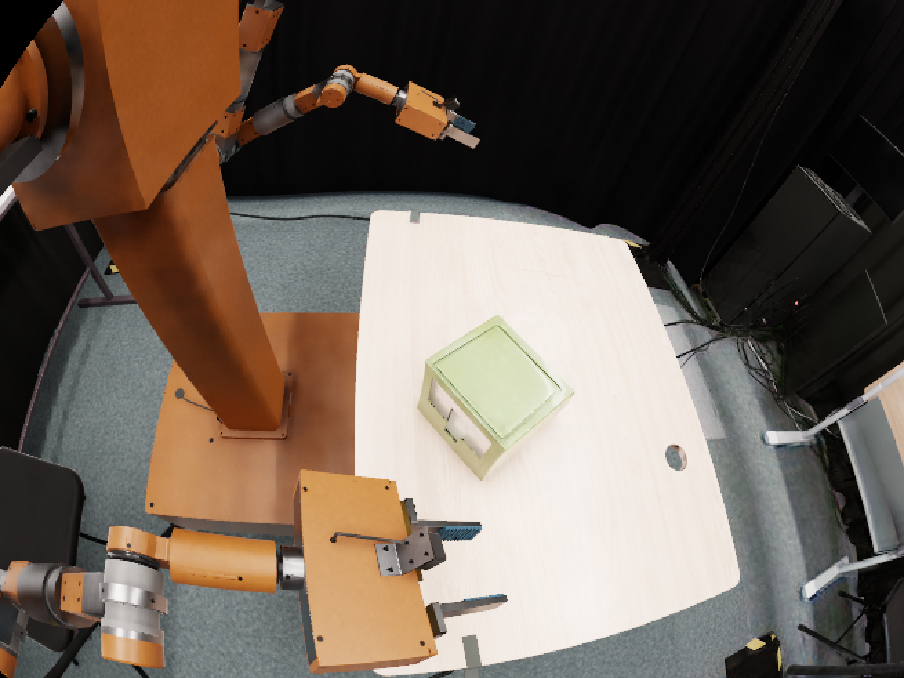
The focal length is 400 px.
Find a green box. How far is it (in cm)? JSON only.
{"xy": [503, 385], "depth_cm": 45.8}
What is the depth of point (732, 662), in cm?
99.8
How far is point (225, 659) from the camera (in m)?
0.69
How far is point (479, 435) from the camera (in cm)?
46.2
